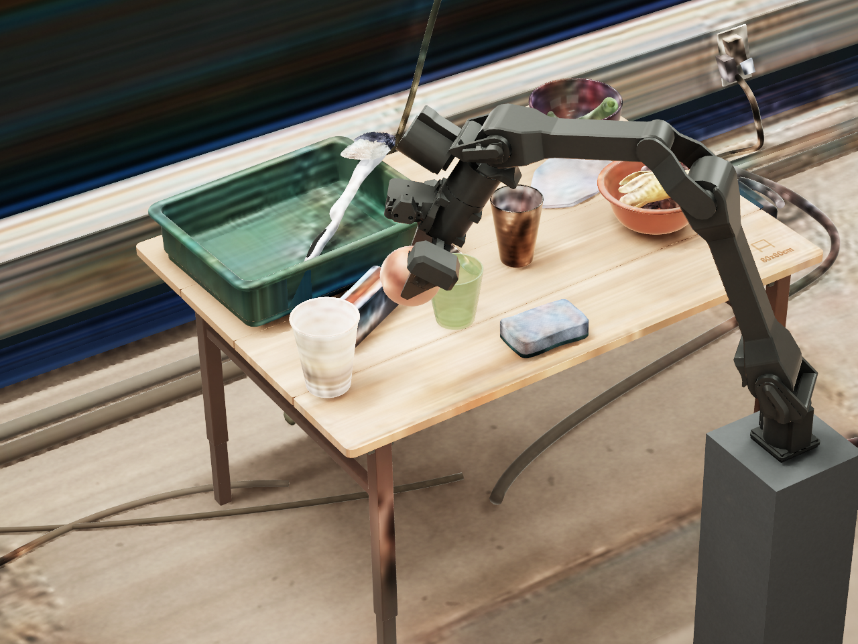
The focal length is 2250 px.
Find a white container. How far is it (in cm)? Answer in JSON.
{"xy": [330, 333], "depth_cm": 294.7}
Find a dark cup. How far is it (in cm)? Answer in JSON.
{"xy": [519, 202], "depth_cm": 317.2}
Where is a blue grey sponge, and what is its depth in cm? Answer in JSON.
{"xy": [529, 341], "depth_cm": 297.9}
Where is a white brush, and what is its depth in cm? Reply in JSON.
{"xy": [371, 143], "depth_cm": 325.6}
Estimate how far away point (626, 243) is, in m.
3.219
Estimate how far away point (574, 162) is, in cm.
338.8
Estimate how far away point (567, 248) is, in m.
3.211
